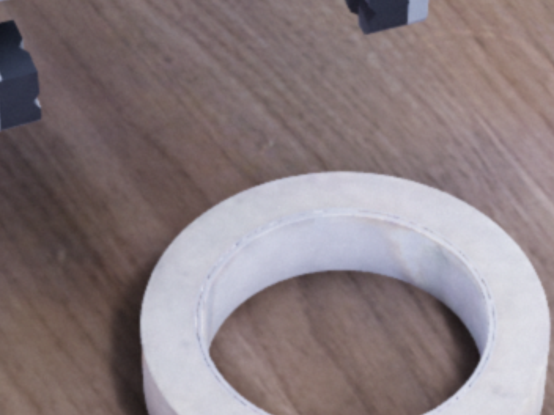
the cream tape roll near (258, 239) camera distance: 81 cm
the spot at (416, 293) distance from lens: 83 cm
the spot at (153, 49) camera range: 90 cm
the spot at (535, 54) camera range: 90 cm
the spot at (240, 326) → the spot at (416, 293) length: 5 cm
camera depth of the spot at (51, 197): 86 cm
Distance (the cream tape roll near (258, 239), the spot at (370, 96)): 9 cm
camera range to the spot at (240, 326): 82 cm
